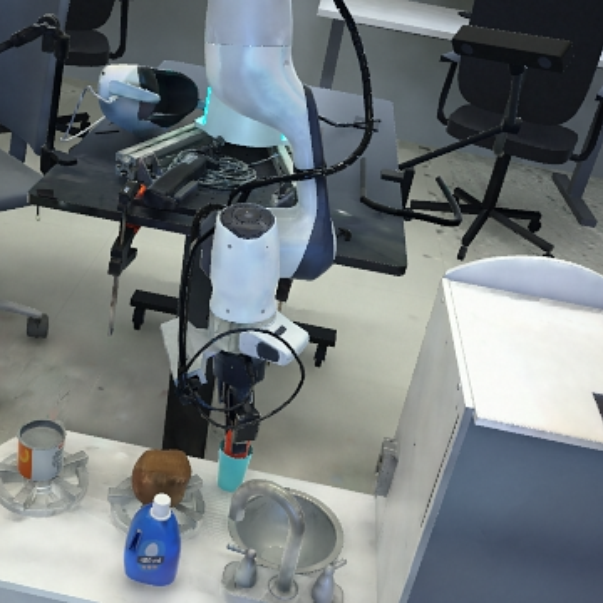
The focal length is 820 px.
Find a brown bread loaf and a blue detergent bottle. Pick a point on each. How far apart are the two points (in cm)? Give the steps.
Brown bread loaf: pixel (161, 478), depth ≈ 109.3 cm
Blue detergent bottle: pixel (141, 558), depth ≈ 100.9 cm
Offset in the image plane ≈ 8.2 cm
Depth offset = 109.3 − 100.9 = 8.4 cm
Distance = √(offset in the image plane² + depth offset²) = √(8.2² + 8.4²) = 11.7 cm
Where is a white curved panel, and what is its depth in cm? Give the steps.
Position in the image: (506, 272)
Edge pixels: (542, 297), (549, 257)
Span in pixels = √((549 − 542)² + (297 − 257)²) = 41 px
Actual span ≈ 5.4 cm
Depth = focal length × actual span ÷ span in pixels = 820 × 5.4 ÷ 41 = 108.0 cm
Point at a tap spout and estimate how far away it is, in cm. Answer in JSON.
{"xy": [295, 530], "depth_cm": 98.5}
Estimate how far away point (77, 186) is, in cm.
132.4
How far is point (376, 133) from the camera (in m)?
1.837
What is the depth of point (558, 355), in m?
0.922
